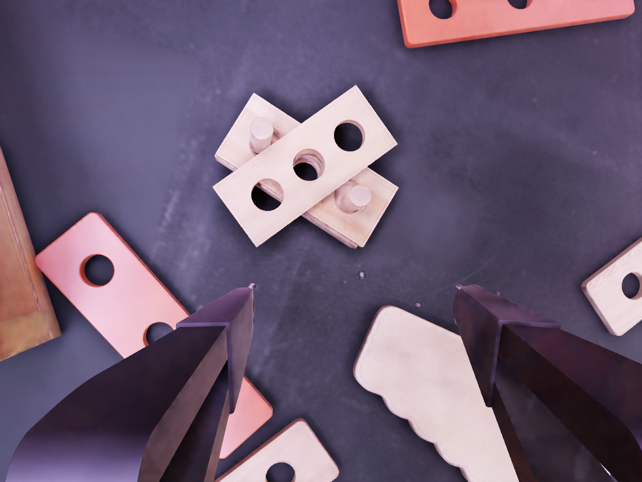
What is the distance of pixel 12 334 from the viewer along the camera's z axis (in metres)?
0.168

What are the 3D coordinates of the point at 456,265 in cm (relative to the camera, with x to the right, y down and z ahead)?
(6.0, 1.1, 23.0)

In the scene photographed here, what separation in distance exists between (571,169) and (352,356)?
0.132 meters

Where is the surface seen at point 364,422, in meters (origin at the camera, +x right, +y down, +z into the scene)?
(0.019, 0.078, 0.224)

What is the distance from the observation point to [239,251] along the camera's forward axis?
0.217 metres

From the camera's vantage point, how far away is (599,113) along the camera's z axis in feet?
0.787

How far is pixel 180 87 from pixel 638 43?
0.693ft

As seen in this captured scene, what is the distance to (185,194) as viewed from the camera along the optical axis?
0.704 ft

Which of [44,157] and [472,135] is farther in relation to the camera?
[472,135]

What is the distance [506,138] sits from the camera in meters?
0.234

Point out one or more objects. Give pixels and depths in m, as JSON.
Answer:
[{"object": "light wooden strip", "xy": [608, 279], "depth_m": 0.234}, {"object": "red-orange strip", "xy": [135, 283], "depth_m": 0.206}, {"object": "thin wooden strip", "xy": [315, 137], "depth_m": 0.201}]

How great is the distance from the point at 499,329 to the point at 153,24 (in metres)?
0.181

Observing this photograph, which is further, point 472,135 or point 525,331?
point 472,135

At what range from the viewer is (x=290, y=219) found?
0.200 m

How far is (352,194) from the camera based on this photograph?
7.30 inches

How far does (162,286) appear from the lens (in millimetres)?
207

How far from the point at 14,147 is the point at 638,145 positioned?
27.3 cm
